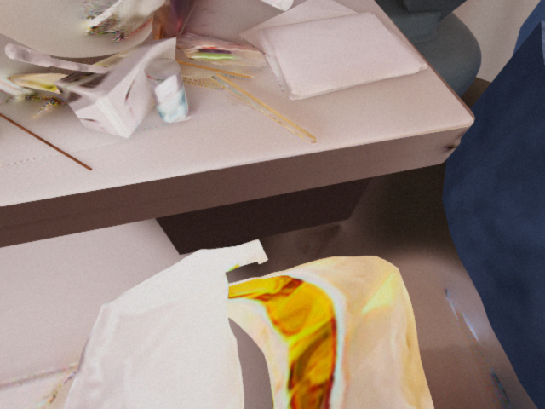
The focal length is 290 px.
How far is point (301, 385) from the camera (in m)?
0.314
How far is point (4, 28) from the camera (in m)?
0.421
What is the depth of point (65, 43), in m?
0.446
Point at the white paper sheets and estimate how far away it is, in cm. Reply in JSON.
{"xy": [344, 60], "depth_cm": 50.9}
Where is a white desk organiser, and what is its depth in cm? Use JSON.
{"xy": [117, 97], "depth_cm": 36.7}
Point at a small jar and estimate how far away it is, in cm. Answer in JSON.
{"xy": [158, 81], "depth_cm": 37.1}
